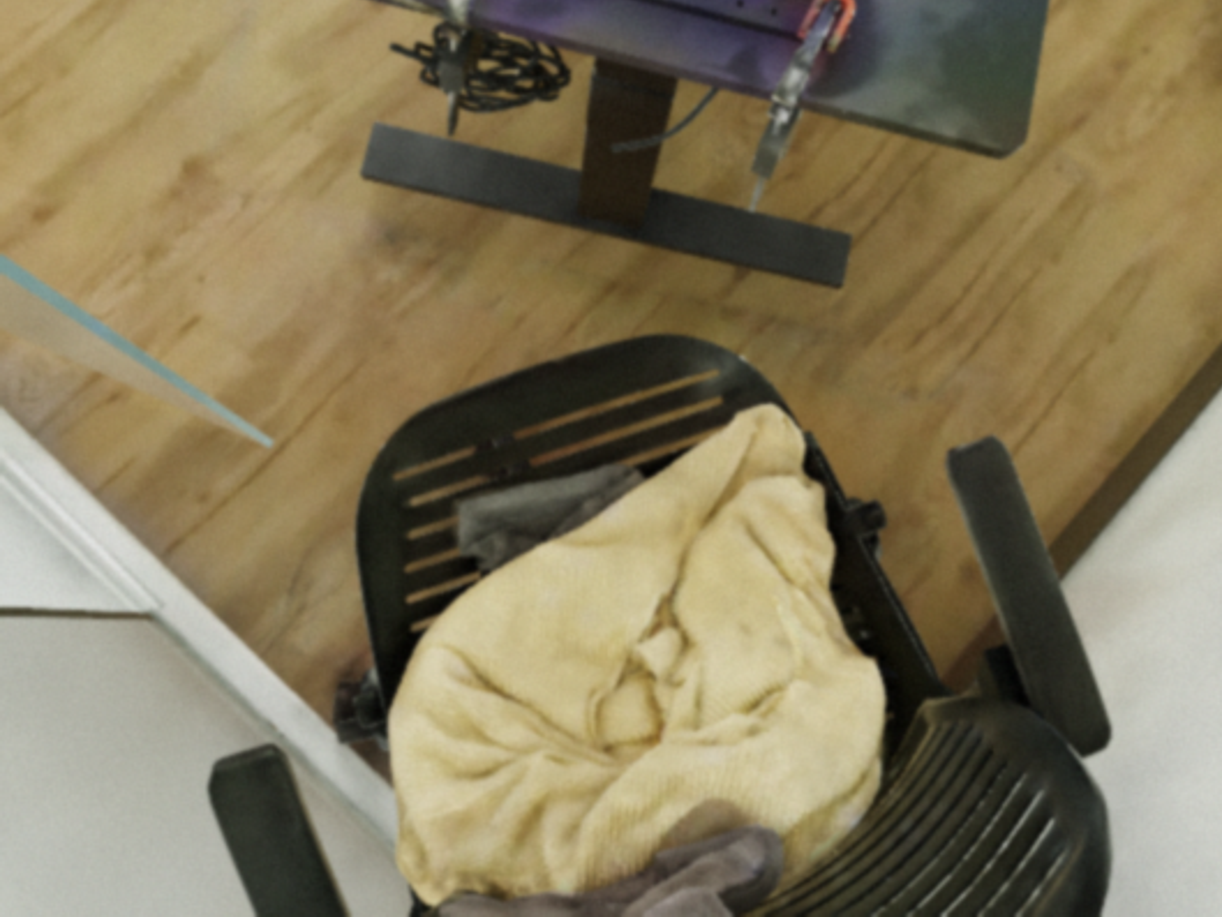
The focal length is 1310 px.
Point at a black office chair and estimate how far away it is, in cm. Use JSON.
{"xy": [941, 731], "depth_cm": 100.5}
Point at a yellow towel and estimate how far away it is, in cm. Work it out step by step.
Pixel: (650, 684)
Opposite edges: (409, 663), (854, 645)
Span in the image = √((854 - 409)² + (663 - 645)²) = 445 px
Physical span ≈ 38.1 cm
Distance = focal length × physical span / span in the image = 1310 × 38.1 / 445 = 112.2 cm
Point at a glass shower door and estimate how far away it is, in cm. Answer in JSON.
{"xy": [19, 285], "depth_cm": 83.3}
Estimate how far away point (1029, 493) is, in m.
1.718
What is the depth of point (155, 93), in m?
1.660
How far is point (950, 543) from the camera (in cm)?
168.9
